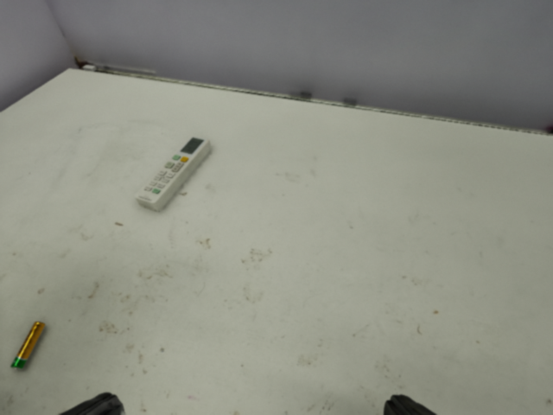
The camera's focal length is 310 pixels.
**Question:** 0.7 m: is the white remote control located at 196,146 farther than that from the camera? Return JSON.
**Answer:** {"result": false}

**Question:** For this image, determine the depth of pixel 164,191. Report lengths in meters. Return JSON.
**Answer:** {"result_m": 0.420}

**Question:** How much extra depth does pixel 317,100 have over pixel 195,150, in meters? Return JSON.
**Answer:** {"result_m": 0.153}

